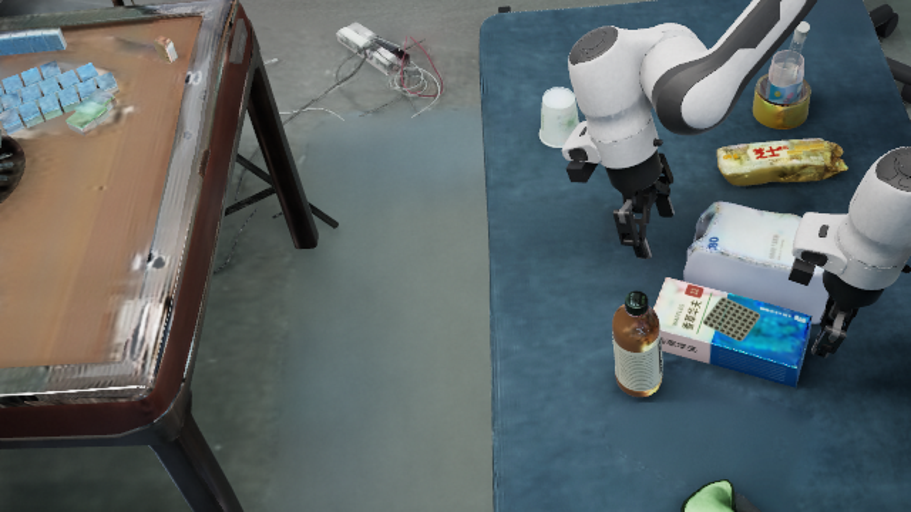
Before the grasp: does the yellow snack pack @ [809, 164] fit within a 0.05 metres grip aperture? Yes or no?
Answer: no
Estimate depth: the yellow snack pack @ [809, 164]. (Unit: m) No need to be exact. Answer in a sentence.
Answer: As far as I can tell, the yellow snack pack @ [809, 164] is 1.7 metres from the camera.
